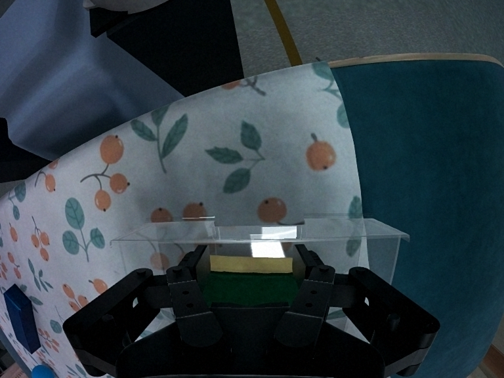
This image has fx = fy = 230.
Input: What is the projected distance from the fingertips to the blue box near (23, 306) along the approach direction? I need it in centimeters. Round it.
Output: 4
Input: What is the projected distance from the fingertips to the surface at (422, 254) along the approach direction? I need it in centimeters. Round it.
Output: 4
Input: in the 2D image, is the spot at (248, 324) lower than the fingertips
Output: yes
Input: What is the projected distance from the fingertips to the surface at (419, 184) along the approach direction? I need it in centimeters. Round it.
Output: 4
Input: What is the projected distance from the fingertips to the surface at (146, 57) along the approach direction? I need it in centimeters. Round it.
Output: 13
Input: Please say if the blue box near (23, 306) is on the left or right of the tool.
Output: left
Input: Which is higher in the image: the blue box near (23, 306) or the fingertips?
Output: the fingertips
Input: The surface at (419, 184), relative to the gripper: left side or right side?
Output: right
